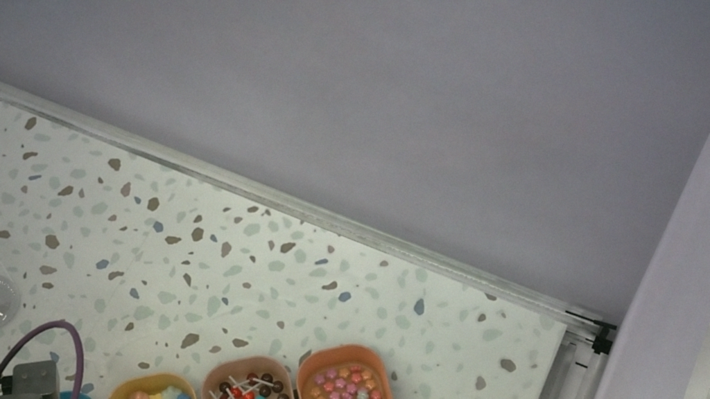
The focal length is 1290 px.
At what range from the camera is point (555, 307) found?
60.26 inches

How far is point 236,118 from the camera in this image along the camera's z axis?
1.501 metres

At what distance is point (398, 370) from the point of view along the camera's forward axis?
1476 millimetres

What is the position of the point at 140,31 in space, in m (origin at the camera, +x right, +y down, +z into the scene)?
(-0.238, -0.187, 1.429)

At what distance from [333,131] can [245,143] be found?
0.157 m

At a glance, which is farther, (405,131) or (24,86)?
(24,86)

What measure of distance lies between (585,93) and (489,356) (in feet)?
1.368

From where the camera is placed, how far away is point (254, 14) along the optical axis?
1301mm

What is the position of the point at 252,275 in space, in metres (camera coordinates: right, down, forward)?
(-0.123, 0.091, 1.536)

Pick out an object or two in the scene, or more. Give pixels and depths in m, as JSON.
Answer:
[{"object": "orange box", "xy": [362, 354], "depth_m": 1.458}]

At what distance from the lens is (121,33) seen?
145.0 cm

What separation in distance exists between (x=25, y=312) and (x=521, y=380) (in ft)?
1.922

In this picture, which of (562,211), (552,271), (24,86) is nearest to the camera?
(562,211)

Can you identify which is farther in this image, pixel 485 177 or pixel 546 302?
pixel 546 302

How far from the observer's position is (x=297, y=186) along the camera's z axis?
1.582 metres

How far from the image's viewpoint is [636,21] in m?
1.066

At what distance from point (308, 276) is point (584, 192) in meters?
0.375

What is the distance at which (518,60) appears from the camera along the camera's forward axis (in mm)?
1179
